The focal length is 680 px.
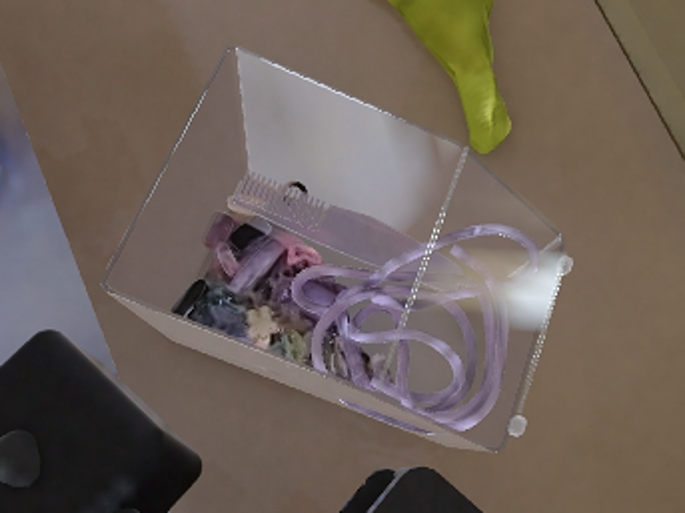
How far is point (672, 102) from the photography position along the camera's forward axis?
0.47 metres

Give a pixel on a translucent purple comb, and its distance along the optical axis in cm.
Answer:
(354,230), 39.6 cm

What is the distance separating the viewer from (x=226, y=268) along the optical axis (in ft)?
1.27

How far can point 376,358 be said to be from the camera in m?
0.36

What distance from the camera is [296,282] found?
0.37m

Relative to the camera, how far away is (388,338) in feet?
1.14

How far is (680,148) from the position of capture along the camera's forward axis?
0.47 meters

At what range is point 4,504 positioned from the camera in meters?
0.12

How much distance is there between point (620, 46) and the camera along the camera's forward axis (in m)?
0.50

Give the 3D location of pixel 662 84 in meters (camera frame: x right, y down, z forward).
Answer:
(0.226, -0.120, 0.472)

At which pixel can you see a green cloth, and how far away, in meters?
(448, 6), 0.457 meters

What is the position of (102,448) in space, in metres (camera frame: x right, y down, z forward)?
(-0.043, 0.035, 0.126)

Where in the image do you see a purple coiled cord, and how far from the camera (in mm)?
[348, 336], 362 mm
